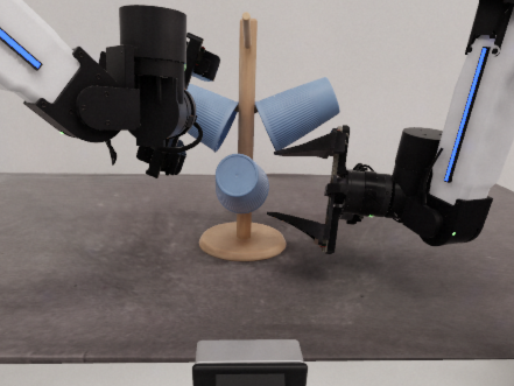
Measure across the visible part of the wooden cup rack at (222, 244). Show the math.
True size ≈ 14.0 cm
Opposite edges: (200, 236), (283, 236)
Size in pixels = 283 - 200 = 83 px
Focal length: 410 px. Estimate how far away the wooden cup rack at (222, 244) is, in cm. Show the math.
Depth = focal length · true size / size in pixels = 410 · 14.0 / 83 = 69.2 cm
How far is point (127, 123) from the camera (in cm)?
36.5
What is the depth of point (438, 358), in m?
0.434
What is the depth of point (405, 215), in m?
0.504
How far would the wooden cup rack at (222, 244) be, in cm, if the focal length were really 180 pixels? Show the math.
Depth = focal length · true size / size in pixels = 180 · 14.0 / 83 = 30.4 cm
